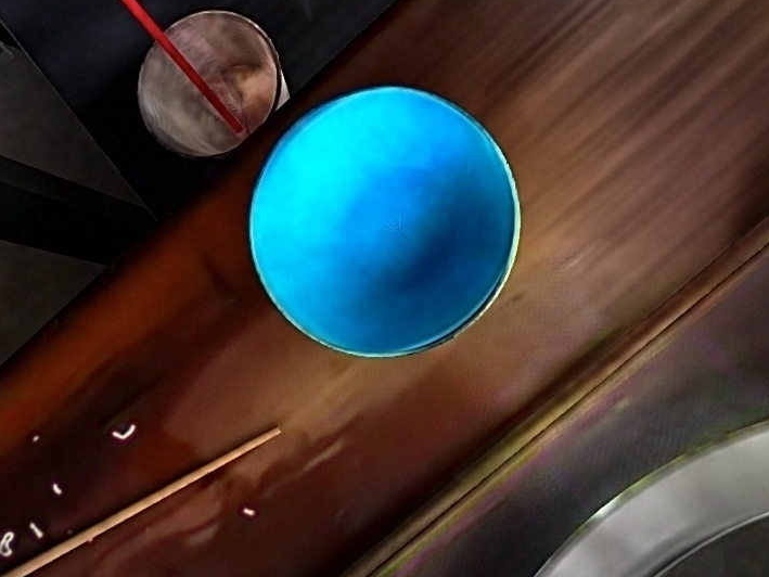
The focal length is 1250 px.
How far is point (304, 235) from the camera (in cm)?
59.1
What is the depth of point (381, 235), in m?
0.596
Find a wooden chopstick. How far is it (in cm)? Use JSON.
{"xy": [128, 510], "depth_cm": 62.3}
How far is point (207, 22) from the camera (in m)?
0.762
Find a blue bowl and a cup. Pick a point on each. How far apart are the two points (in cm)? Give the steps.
Blue bowl: at (364, 242), depth: about 59.8 cm
Cup: at (193, 79), depth: about 76.8 cm
Difference across the image: about 12.6 cm
Depth difference = 76.8 - 59.8 = 17.0 cm
Total distance = sqrt(difference across the image^2 + depth difference^2) = sqrt(12.6^2 + 17.0^2) = 21.2 cm
